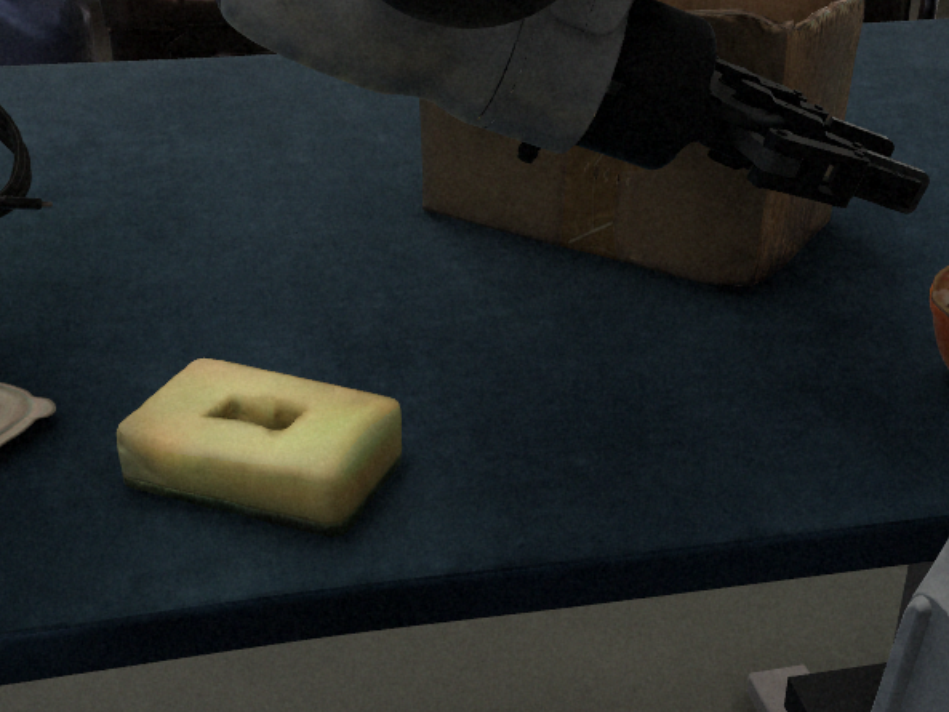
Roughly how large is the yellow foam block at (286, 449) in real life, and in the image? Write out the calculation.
Actual size ~ 12.0 cm
Edges: (132, 412), (390, 475)
Size in the image = sqrt((390 - 132)**2 + (475 - 412)**2) = 266 px
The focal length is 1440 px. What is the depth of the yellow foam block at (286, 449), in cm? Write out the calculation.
Distance = focal length * actual size / size in the image = 1440 * 12.0 / 266 = 65.0 cm
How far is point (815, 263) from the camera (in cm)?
88.2
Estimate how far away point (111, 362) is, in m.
0.76
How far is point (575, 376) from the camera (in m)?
0.76
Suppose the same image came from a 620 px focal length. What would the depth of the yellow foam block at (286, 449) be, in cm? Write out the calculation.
Distance = focal length * actual size / size in the image = 620 * 12.0 / 266 = 28.0 cm
